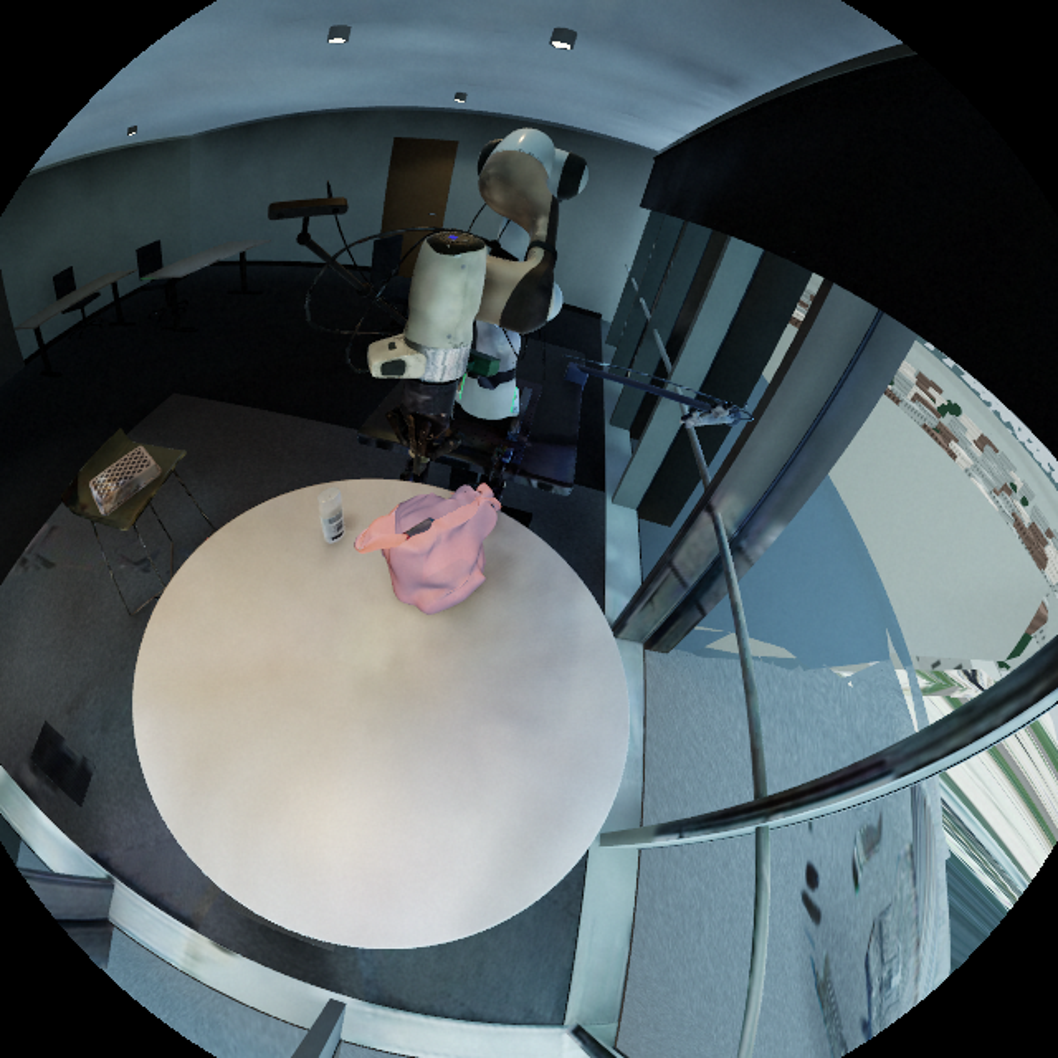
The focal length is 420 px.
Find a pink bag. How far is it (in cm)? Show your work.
Pixel: (453, 556)
Endpoints: (391, 584), (492, 497)
Span in the image = sqrt((492 - 391)^2 + (584 - 497)^2) = 133 px
Physical span ≈ 22.9 cm
Depth = focal length * physical span / span in the image = 420 * 22.9 / 133 = 72.3 cm
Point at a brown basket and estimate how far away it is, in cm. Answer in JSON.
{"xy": [139, 465], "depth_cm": 108.1}
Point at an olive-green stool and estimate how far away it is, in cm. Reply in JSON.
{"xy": [109, 455], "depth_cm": 109.5}
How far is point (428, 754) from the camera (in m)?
0.57
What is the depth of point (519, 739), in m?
0.62
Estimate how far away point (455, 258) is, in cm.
38.7
